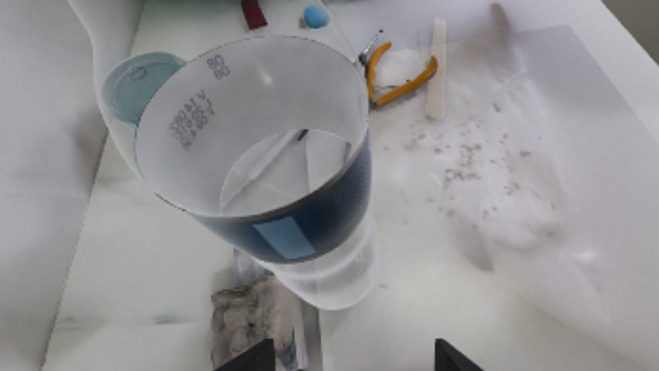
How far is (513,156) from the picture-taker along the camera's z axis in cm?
24.5

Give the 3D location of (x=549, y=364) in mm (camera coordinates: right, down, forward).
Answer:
(141, 113, 174)

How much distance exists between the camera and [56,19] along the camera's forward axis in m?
0.313

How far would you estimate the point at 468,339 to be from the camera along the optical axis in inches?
7.49

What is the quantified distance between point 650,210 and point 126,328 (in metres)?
0.398

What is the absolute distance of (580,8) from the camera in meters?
0.316

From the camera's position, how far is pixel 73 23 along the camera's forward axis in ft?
1.085

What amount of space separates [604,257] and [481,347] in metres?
0.113

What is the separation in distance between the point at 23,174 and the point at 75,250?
0.219ft

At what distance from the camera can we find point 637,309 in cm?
17.6

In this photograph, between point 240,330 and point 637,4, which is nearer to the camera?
point 240,330

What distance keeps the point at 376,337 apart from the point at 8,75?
1.066 feet

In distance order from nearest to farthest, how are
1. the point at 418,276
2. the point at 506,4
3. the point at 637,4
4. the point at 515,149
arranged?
the point at 418,276, the point at 515,149, the point at 506,4, the point at 637,4

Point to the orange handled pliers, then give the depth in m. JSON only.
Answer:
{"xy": [411, 86], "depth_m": 0.290}

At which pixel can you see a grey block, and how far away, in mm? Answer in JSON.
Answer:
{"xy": [299, 356], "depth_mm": 190}

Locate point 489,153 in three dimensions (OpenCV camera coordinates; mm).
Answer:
(143, -28, 251)

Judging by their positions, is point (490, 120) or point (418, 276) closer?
point (418, 276)

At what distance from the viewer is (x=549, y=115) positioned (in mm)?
258

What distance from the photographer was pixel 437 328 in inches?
7.77

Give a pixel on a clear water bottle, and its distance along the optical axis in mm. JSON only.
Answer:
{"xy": [209, 0], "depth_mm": 47}
